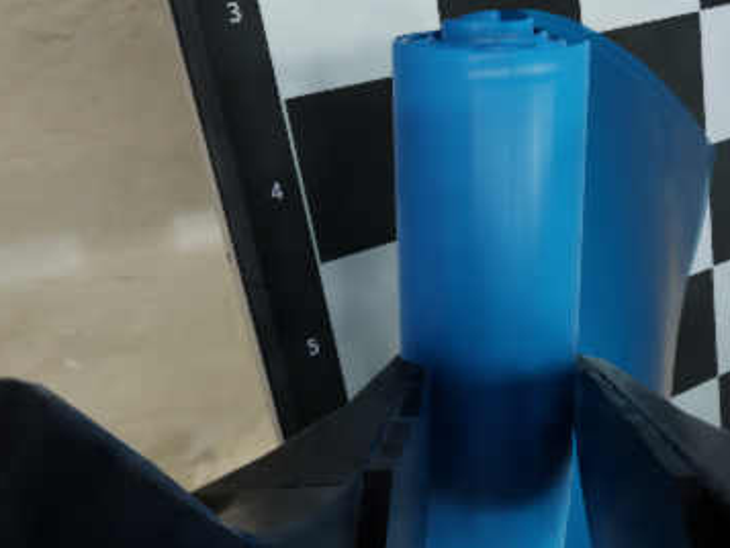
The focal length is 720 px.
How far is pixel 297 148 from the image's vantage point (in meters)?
0.146

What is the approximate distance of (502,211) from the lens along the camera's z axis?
10.1 cm

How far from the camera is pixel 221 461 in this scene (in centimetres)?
50.7

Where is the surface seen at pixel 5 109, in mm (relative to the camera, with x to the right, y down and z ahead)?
(-182, -90, 400)

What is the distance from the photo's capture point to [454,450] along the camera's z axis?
0.398 feet

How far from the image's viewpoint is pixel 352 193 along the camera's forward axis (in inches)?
6.00

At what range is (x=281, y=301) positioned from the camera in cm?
15.6

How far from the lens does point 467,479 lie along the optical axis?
12.3 centimetres

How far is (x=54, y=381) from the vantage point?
457 mm

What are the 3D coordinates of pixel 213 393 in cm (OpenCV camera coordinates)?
(-8.8, 7.0, 48.9)

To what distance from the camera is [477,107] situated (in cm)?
9.5
